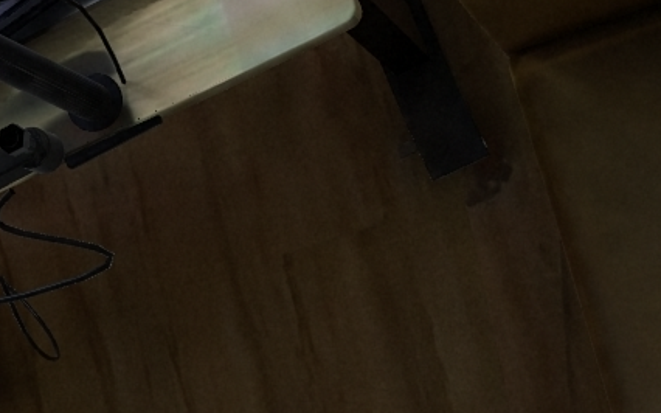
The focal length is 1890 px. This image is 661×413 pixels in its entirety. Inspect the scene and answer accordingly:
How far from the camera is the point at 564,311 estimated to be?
235.5cm

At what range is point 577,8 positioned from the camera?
6.163 feet

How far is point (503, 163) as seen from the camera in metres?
2.408

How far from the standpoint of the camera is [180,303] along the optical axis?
8.234 feet

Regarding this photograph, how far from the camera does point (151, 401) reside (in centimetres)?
250.1

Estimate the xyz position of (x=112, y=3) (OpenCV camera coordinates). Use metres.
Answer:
(-0.194, -0.181, 1.711)

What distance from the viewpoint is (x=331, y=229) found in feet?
8.083

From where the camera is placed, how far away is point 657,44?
1.918 meters

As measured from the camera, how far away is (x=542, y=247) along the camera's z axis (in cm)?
237.6

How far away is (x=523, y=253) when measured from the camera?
238.2 centimetres
